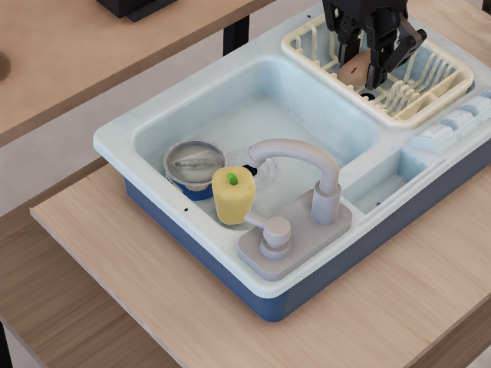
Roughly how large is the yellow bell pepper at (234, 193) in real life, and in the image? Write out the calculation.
True span: about 5.8 cm
Edges: (231, 167), (238, 223)
Span in the image = sqrt((238 - 231)^2 + (223 - 167)^2) = 56 px
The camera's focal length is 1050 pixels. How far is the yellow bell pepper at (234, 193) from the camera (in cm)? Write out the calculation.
Depth = focal length * true span / span in the image = 1050 * 5.8 / 56 = 108.8 cm
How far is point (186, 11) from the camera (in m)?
1.34
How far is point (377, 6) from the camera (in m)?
1.05
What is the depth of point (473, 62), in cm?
114.2
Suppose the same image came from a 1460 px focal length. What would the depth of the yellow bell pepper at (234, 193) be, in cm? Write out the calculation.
Depth = focal length * true span / span in the image = 1460 * 5.8 / 56 = 151.2 cm
